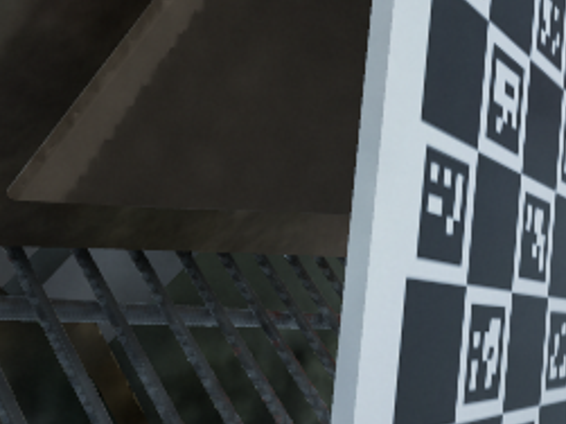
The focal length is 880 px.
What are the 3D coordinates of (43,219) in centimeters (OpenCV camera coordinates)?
(-5.1, 0.2, 20.4)

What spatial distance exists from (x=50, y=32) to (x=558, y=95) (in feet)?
0.298

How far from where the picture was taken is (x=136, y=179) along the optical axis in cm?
14.6

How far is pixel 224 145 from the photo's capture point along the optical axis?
156 mm

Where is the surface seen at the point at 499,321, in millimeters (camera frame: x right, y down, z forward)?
(35, 18, 138)

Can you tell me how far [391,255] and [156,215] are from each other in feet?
0.438

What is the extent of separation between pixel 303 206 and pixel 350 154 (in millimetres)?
16

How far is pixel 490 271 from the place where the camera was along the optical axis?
133mm

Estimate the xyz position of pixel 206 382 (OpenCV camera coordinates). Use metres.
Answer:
(-0.018, 0.042, 0.222)

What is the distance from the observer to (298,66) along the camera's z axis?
0.154 m

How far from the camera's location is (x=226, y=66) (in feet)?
0.457

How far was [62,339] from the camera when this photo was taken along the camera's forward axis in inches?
7.69

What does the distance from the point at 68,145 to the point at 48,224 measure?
0.082 meters

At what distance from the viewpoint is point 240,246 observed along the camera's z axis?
0.276 metres

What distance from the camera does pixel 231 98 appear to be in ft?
0.481

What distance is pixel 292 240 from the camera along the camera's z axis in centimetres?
29.7

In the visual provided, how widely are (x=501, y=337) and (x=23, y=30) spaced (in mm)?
95
